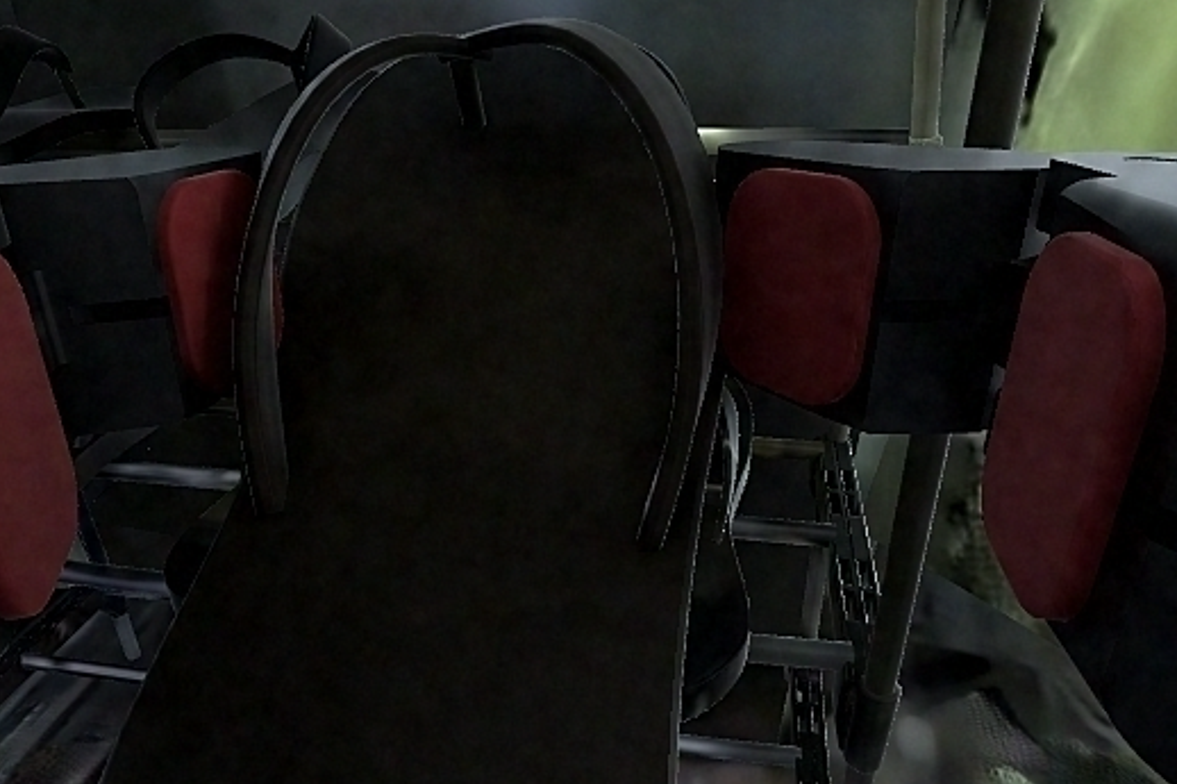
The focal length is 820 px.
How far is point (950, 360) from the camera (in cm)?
11.8
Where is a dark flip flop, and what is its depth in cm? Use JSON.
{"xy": [491, 339], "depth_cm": 16.0}
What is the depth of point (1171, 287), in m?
0.06
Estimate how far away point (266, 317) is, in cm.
13.6
